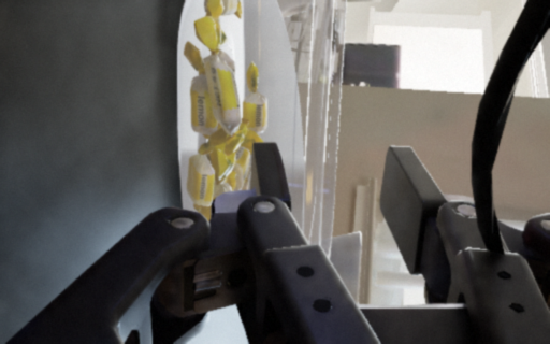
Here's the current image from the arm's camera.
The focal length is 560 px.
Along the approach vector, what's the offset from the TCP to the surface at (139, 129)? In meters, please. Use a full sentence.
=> In the pointing direction, the distance still to close between the jaws and the surface at (139, 129) is 0.017 meters.
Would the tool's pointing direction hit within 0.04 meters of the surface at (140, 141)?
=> no
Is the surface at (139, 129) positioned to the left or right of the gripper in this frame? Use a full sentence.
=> Relative to my fingers, the surface at (139, 129) is on my left.
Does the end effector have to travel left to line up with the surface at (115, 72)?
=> yes
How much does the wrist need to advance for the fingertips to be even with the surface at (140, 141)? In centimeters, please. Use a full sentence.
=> In the gripper's forward direction, the gap from the tips to the surface at (140, 141) measures 1.7 centimeters.
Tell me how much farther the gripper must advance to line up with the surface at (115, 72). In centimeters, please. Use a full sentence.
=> The approach-axis offset between the TCP and the surface at (115, 72) is 0.5 centimeters.
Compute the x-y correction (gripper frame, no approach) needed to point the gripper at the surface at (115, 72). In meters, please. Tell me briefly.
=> It's 0.062 meters to the left and 0.031 meters up.
